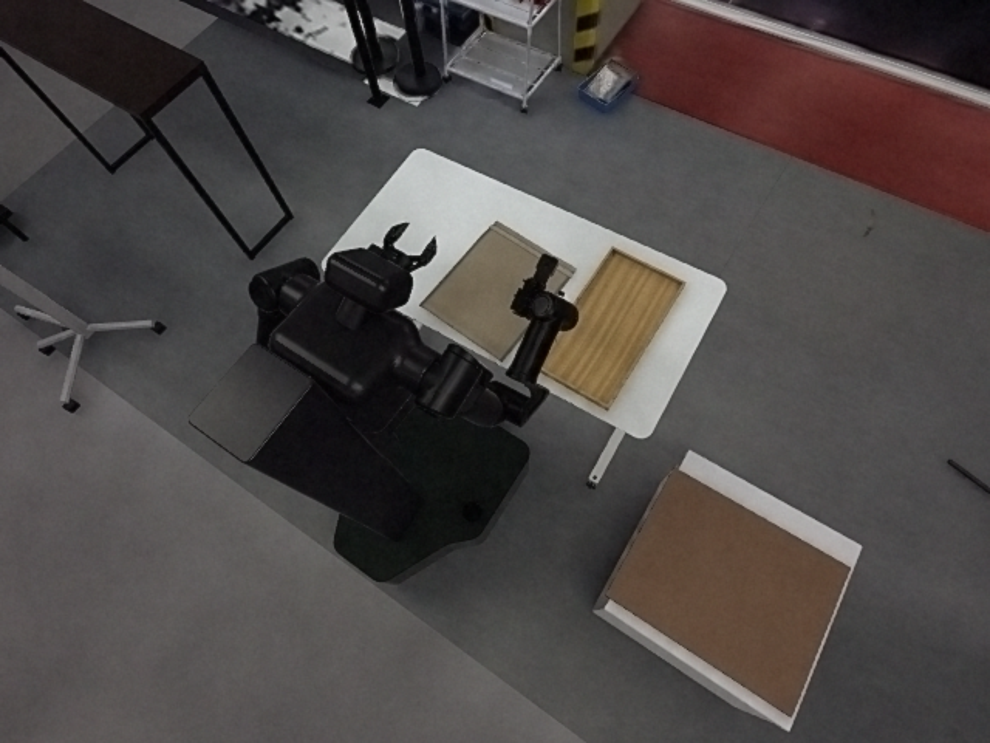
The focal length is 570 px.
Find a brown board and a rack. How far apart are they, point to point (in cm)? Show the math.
Brown board: at (695, 588), depth ≈ 173.2 cm
Rack: at (518, 13), depth ≈ 283.7 cm
Difference in the image plane ≈ 249.8 cm
Depth difference = 283.7 - 173.2 = 110.5 cm
Distance = √(difference in the image plane² + depth difference²) = √(249.8² + 110.5²) = 273.1 cm
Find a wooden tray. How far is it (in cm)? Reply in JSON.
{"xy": [596, 358], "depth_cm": 170.2}
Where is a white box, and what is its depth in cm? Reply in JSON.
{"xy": [726, 488], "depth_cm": 186.5}
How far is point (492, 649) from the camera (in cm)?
211.9
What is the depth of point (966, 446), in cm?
231.8
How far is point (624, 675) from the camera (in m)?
2.060
